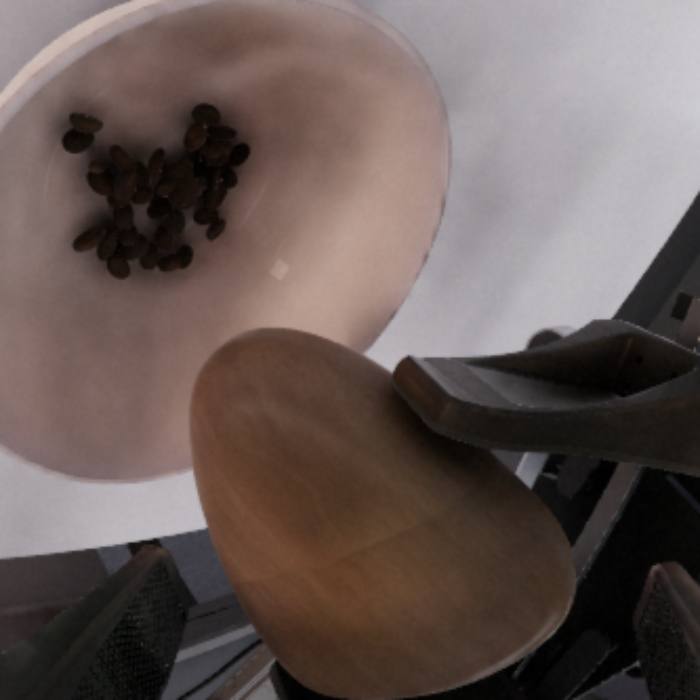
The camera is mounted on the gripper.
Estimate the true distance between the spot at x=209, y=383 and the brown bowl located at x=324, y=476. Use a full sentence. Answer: Measured in 3D, the distance from the spot at x=209, y=383 to the brown bowl located at x=324, y=476 is 2.8 centimeters.
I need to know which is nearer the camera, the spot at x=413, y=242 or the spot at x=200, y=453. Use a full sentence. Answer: Out of the spot at x=413, y=242 and the spot at x=200, y=453, closest to the camera is the spot at x=200, y=453.
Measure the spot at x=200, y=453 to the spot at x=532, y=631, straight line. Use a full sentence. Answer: The direct distance between the spot at x=200, y=453 and the spot at x=532, y=631 works out to 7.5 centimeters.
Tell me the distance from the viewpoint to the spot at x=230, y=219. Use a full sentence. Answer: The z-distance from the camera to the spot at x=230, y=219 is 19.8 centimeters.
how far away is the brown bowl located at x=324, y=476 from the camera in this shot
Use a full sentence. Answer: The photo places the brown bowl located at x=324, y=476 at a depth of 9.9 centimeters.
